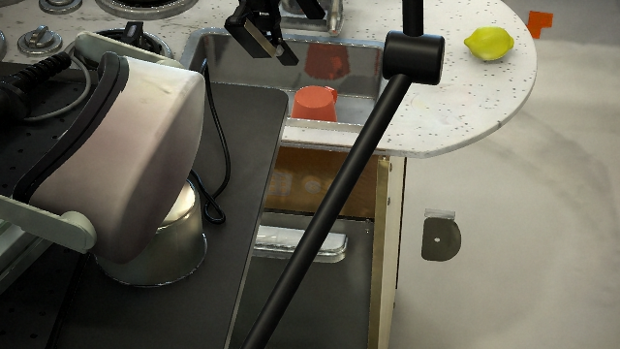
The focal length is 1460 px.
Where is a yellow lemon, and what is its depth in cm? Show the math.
Pixel: (488, 48)
Edge pixels: (474, 56), (504, 29)
Size in the image = √((504 − 474)² + (56 − 29)²) = 40 px
Physical size ≈ 4.7 cm
Depth = focal length × physical size ÷ size in the image = 1460 × 4.7 ÷ 40 = 171.6 cm
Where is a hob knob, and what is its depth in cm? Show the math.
Pixel: (37, 42)
Edge pixels: (27, 46), (51, 32)
Size in the image = √((51 − 27)² + (46 − 32)²) = 28 px
Physical size ≈ 3.5 cm
Depth = focal length × physical size ÷ size in the image = 1460 × 3.5 ÷ 28 = 182.5 cm
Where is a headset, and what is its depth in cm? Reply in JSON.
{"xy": [139, 162], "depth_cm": 110.0}
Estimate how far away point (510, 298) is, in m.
2.233
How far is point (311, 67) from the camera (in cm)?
177.9
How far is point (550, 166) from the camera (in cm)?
249.2
